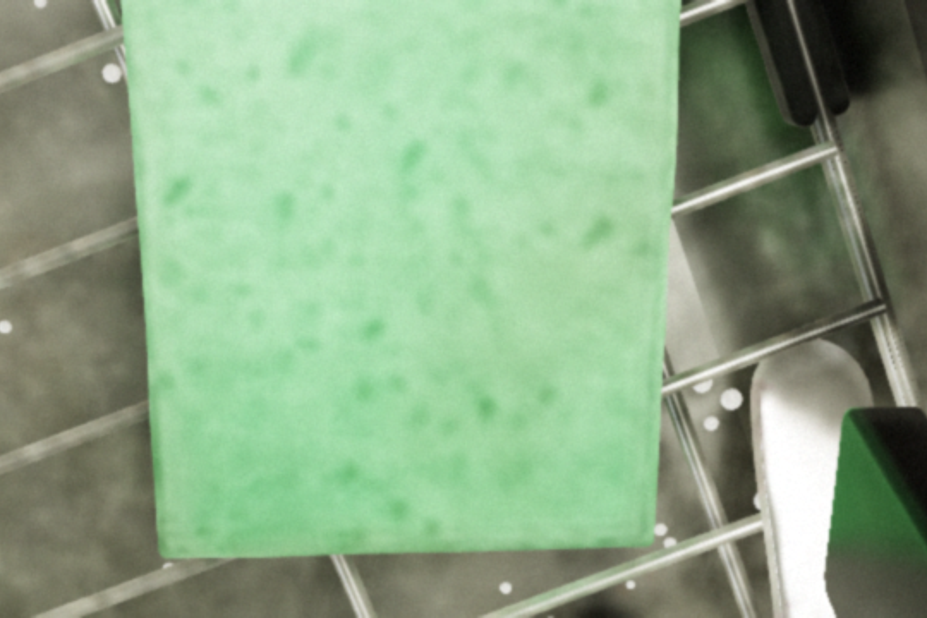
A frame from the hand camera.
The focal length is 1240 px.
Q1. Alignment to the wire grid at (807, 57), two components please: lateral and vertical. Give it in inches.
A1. 2.3 in to the right and 1.0 in up

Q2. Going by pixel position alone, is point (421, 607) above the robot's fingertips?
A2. no

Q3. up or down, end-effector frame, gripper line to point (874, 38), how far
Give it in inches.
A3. 1.1 in up

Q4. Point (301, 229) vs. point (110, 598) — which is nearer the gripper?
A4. point (301, 229)

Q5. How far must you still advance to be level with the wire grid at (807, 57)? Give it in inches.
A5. 2.8 in

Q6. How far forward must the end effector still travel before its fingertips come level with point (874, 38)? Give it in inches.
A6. 2.8 in

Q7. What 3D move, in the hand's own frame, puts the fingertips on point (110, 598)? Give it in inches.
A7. 2.0 in to the left, 2.2 in down and 1.8 in forward

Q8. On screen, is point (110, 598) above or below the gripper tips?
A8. below

